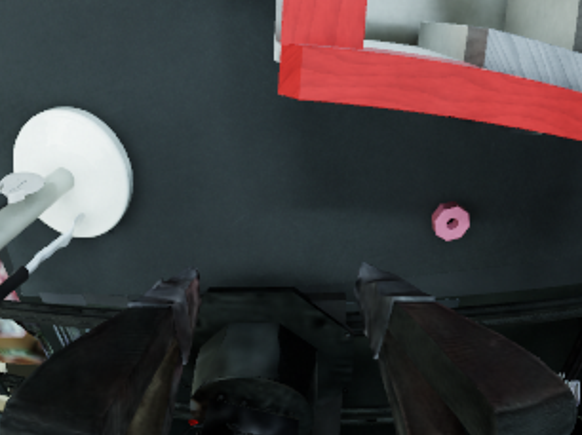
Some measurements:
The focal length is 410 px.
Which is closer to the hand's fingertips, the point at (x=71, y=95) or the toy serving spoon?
The toy serving spoon — that one's closer.
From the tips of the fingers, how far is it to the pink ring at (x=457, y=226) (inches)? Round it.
Something like 11 inches.
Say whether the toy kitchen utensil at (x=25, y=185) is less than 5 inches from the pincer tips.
No.
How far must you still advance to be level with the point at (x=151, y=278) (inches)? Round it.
Close to 9 inches.
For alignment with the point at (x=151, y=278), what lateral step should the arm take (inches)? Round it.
5 inches to the left to line up with the point at (x=151, y=278).
